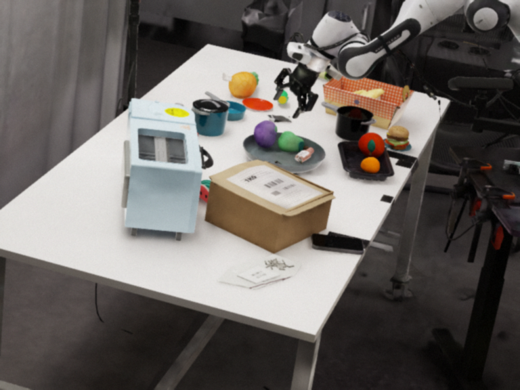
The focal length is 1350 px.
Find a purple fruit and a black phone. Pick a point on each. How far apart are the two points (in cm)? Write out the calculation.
Purple fruit: at (262, 131), depth ≈ 406.3 cm
Black phone: at (328, 246), depth ≈ 353.3 cm
Gap in the image plane ≈ 37.0 cm
Depth gap = 406.3 - 353.3 = 53.0 cm
Total distance = sqrt(gap in the image plane^2 + depth gap^2) = sqrt(37.0^2 + 53.0^2) = 64.6 cm
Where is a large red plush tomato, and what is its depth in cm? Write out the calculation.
Position in the image: (375, 143)
Opposite edges: (362, 136), (381, 154)
Size in the image = sqrt((381 - 362)^2 + (154 - 136)^2) = 26 px
Real size ≈ 7.9 cm
Distance from the camera = focal length * real size / size in the image = 1350 * 7.9 / 26 = 410.2 cm
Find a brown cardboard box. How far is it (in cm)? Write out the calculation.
Position in the image: (271, 219)
Opposite edges: (210, 180), (321, 230)
Size in the image = sqrt((321 - 210)^2 + (230 - 180)^2) = 122 px
Real size ≈ 33.2 cm
Distance from the camera = focal length * real size / size in the image = 1350 * 33.2 / 122 = 367.4 cm
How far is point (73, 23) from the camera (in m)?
5.109
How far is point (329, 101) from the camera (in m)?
4.424
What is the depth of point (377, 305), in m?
4.907
